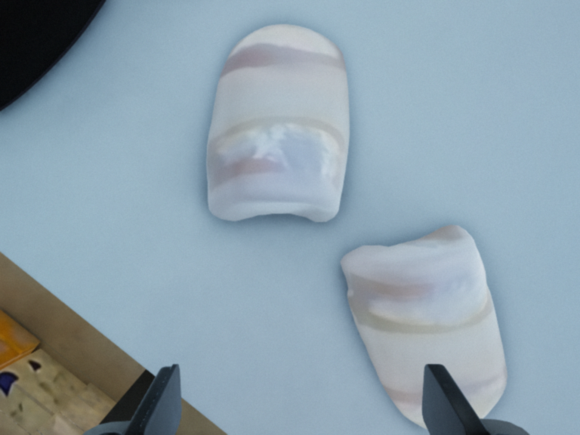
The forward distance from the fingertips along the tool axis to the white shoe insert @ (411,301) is 46mm.
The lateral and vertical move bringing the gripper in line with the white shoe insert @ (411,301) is 55mm to the right and 10mm up.
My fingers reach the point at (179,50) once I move 67mm to the left, 137mm up and 102mm forward.
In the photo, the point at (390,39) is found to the right of the gripper.
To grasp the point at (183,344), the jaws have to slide left.
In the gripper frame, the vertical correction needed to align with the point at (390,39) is 145mm up.
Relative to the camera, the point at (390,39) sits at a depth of 242mm.
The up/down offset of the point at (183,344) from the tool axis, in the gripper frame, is 25mm down.
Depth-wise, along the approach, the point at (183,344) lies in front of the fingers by 70mm.
